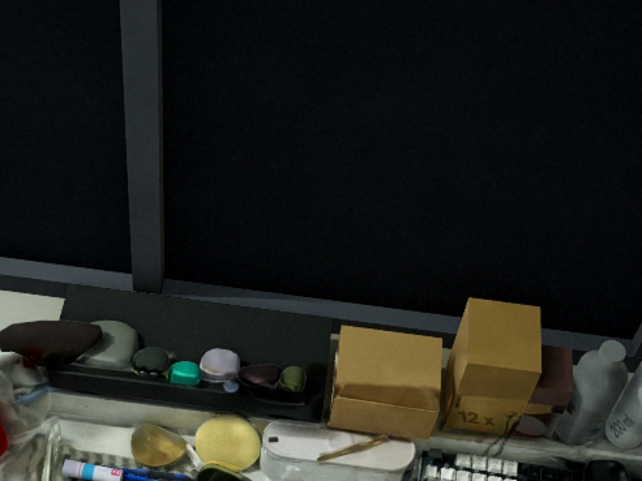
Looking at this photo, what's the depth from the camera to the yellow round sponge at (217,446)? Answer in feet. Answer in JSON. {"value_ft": 4.8}
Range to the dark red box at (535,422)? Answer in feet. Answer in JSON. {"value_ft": 4.8}
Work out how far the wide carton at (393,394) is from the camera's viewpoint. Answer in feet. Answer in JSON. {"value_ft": 4.7}
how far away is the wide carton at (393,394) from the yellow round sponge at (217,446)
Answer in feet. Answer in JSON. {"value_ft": 0.7}
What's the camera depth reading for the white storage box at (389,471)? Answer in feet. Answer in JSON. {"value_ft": 4.7}
